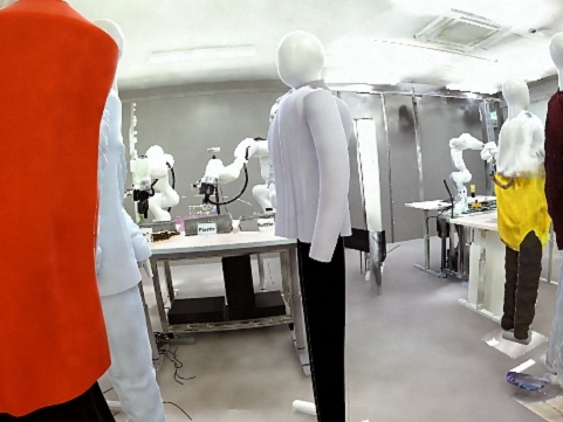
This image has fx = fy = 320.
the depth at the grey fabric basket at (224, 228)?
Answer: 189 centimeters
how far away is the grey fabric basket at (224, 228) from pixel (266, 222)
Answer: 25 centimeters
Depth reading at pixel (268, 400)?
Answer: 152 centimeters
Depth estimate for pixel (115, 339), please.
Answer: 85 centimeters
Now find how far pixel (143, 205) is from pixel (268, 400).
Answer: 124 centimeters
